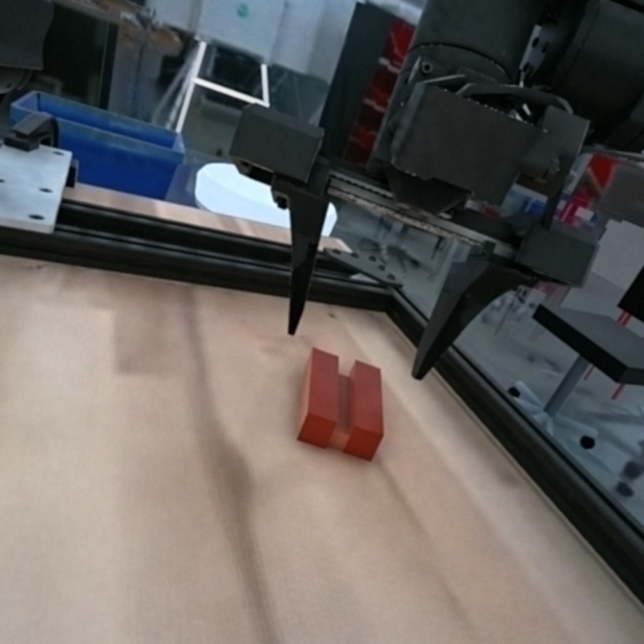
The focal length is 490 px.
Prompt: Range to the surface at 251,412? Reply in plain English.
Response: That's 10.0 inches.

Prompt: How far is the surface at 251,412 to the surface at 310,162? Reply in plain English.
Response: Estimated: 5.0 inches.

Prompt: Depth estimate for the surface at 157,267, please. Reply in plain English.
Response: About 13.7 inches from the camera.

Prompt: From where the camera stands, is the surface at 310,162 or the surface at 17,636 closer? Reply in plain English.
Response: That's the surface at 17,636.

